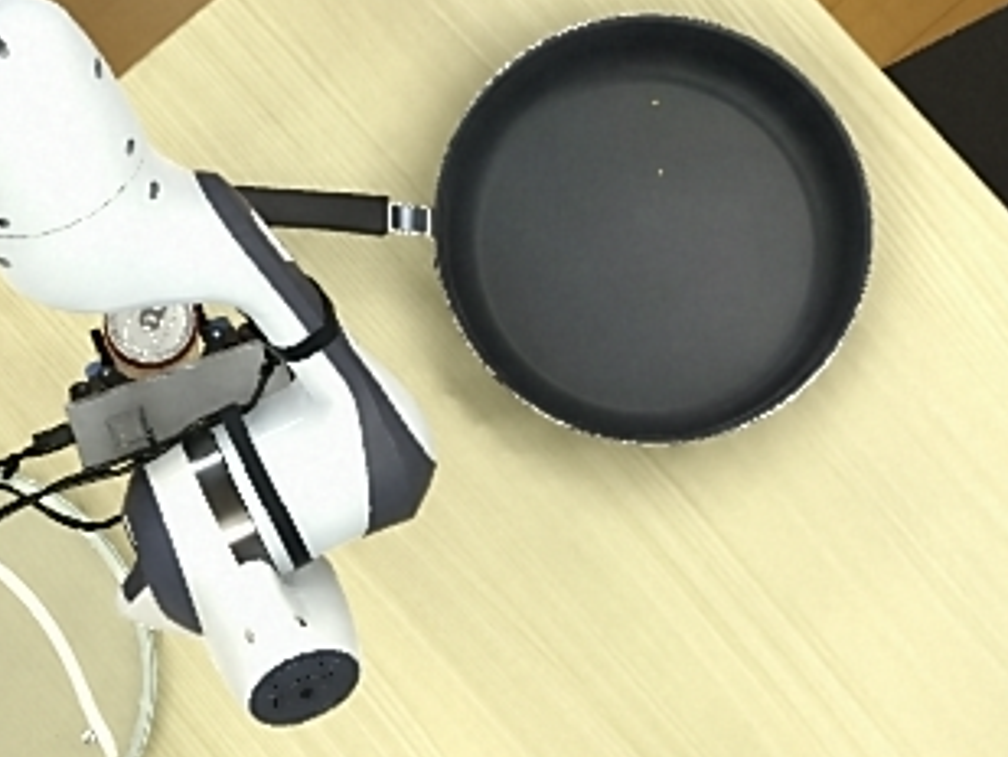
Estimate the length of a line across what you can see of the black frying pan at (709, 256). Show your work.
Physical span ≈ 26.1 cm
Opposite edges: (499, 70), (678, 443)
Span in pixels = √((678 - 499)² + (443 - 70)²) = 414 px
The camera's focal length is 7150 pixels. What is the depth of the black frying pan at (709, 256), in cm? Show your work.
Distance = focal length × physical span / span in pixels = 7150 × 26.1 / 414 = 450.8 cm
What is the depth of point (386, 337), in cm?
453.6
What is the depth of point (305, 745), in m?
4.483
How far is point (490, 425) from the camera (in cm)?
452.7
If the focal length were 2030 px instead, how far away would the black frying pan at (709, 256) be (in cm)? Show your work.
Distance = focal length × physical span / span in pixels = 2030 × 26.1 / 414 = 128.0 cm
